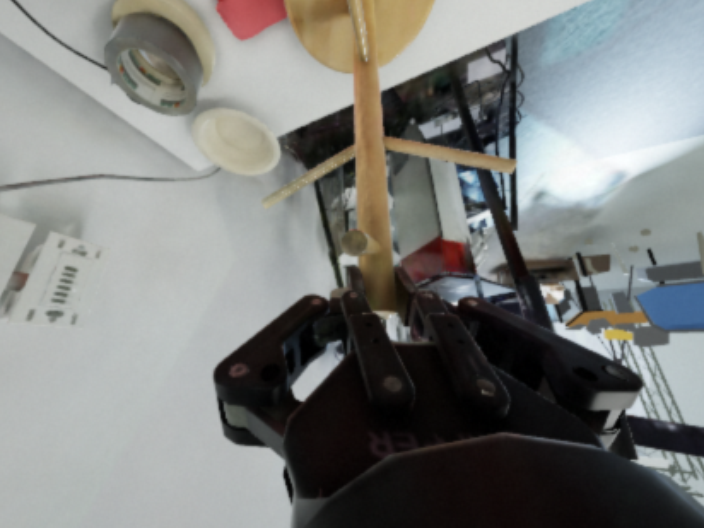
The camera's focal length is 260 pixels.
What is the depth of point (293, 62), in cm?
37.9
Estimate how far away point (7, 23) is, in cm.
33.7
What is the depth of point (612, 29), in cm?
95.0
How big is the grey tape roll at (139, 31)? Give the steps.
Physical span ≈ 11.5 cm
Edges: (136, 103), (175, 25)
Apparent span = √((175 − 136)² + (103 − 25)²) = 87 px
